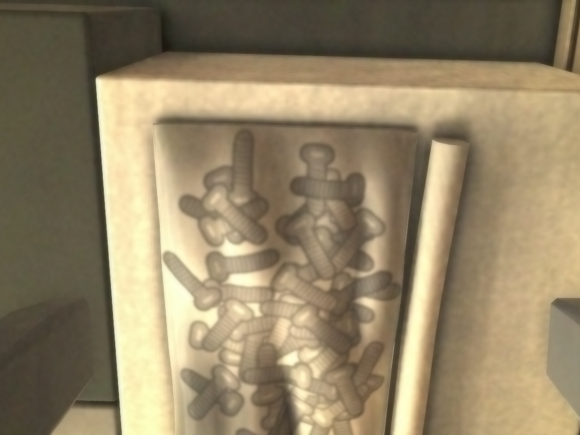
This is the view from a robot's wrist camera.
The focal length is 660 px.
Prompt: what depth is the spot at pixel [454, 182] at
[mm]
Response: ~138 millimeters

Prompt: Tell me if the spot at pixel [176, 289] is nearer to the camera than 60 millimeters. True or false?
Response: false

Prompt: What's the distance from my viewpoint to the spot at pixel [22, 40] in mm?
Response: ~141 millimeters

